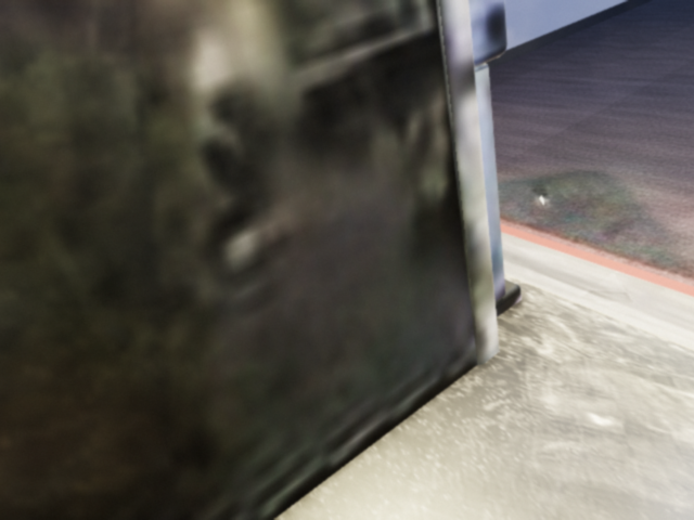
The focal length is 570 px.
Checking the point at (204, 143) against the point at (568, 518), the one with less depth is the point at (204, 143).
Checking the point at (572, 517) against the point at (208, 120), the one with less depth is the point at (208, 120).
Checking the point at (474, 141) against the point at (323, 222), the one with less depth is the point at (323, 222).
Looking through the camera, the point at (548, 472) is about 421 millimetres away.
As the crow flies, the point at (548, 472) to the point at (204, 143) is 337 millimetres.
